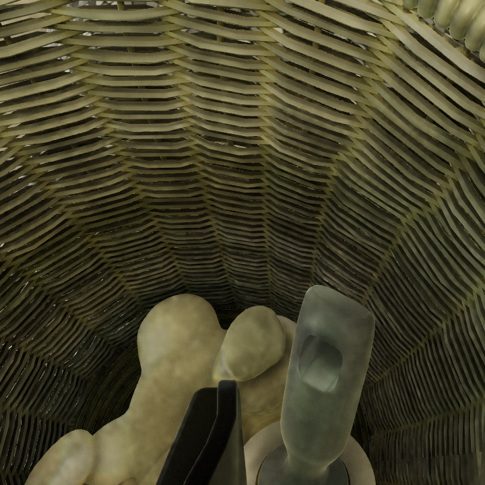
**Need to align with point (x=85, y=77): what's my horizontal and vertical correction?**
8.9cm left and 5.3cm up

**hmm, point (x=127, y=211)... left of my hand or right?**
left

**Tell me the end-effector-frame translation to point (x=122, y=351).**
13.5cm left, 11.3cm down and 26.9cm forward

